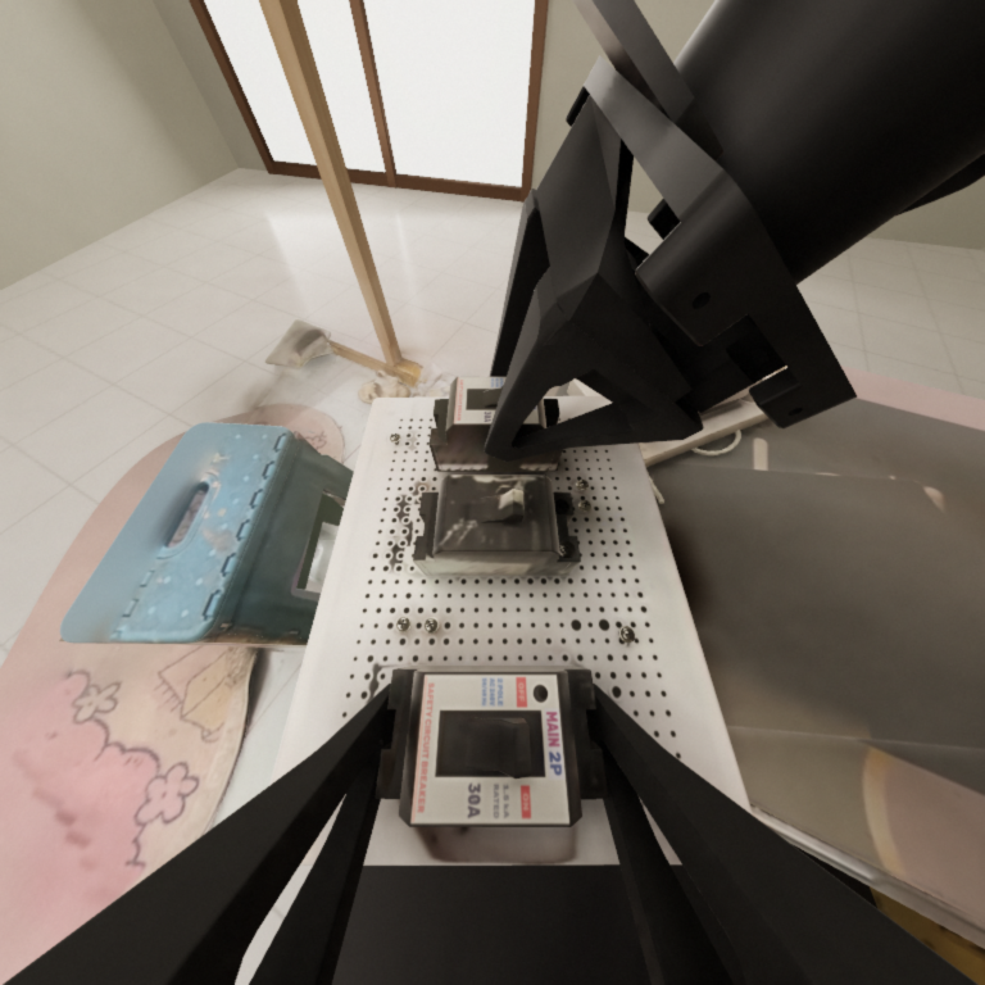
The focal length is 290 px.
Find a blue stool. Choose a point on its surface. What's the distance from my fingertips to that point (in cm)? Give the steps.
Where the fingertips would meet: at (491, 697), depth ≈ 10.1 cm
Blue stool: at (218, 513), depth ≈ 33.3 cm
Ahead = object depth − fingertip depth = 33.3 − 10.1 = 23.2 cm
Right of the fingertips ≈ -31.5 cm
Down from the fingertips ≈ -4.7 cm
Distance = √(ahead² + right² + down²) = √(23.2² + (-31.5)² + (-4.7)²) = 39.4 cm
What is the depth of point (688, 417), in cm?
8.7
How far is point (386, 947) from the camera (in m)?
0.30
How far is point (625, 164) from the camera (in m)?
0.08
